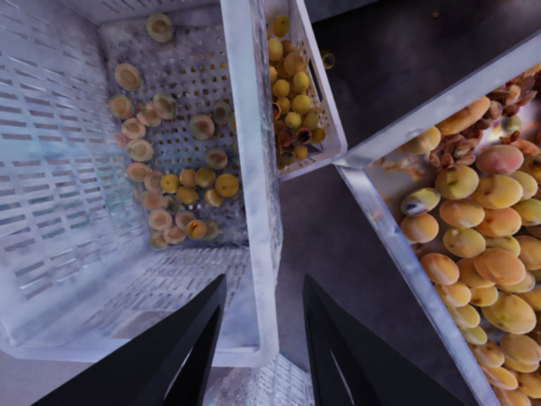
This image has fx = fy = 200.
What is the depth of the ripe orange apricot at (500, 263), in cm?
25.3
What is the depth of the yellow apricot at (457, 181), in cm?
25.3
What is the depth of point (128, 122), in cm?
41.4
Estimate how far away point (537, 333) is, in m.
0.307
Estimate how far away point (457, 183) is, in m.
0.248
